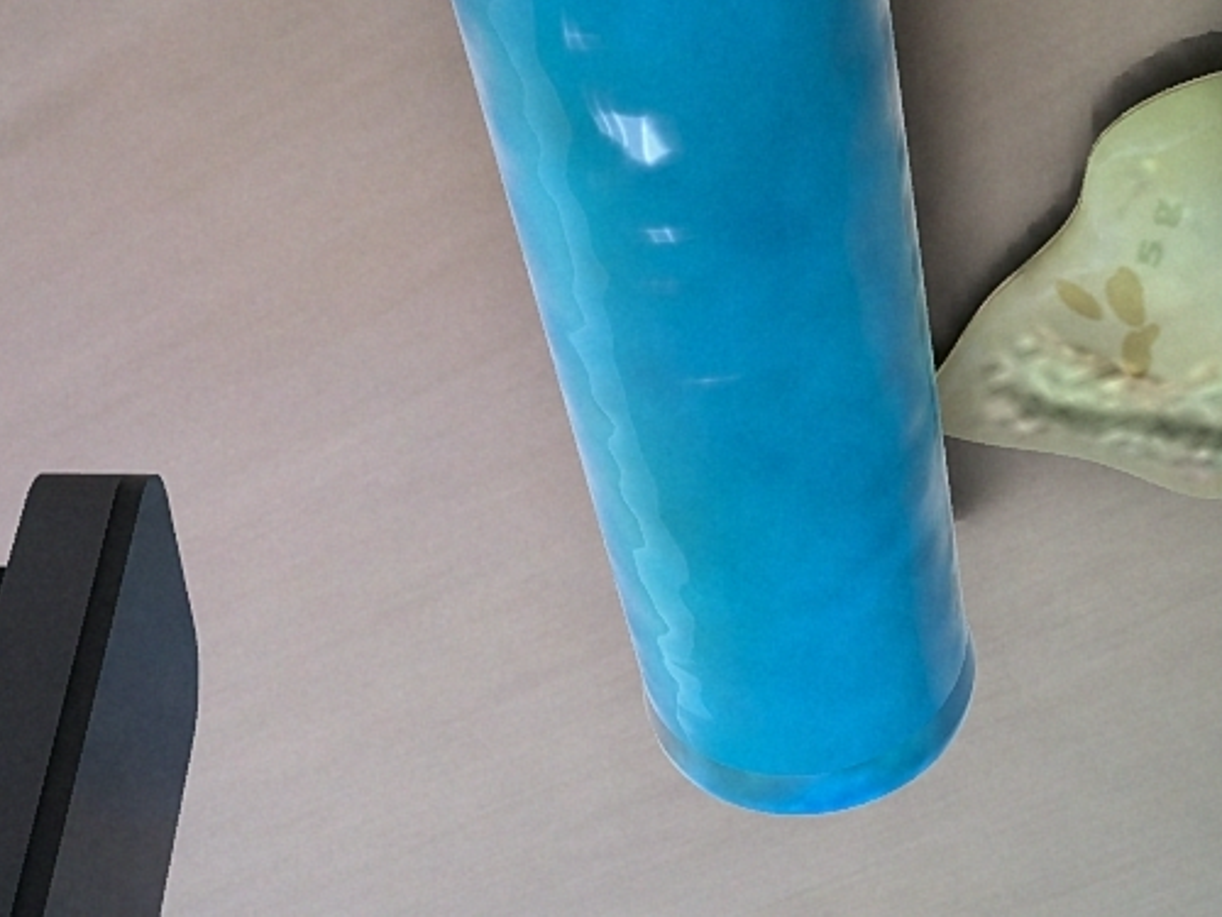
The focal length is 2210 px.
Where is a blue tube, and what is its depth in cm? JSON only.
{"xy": [746, 412], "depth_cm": 24.5}
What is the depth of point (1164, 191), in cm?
27.0
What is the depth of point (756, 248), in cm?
23.0
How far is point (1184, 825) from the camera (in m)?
0.373
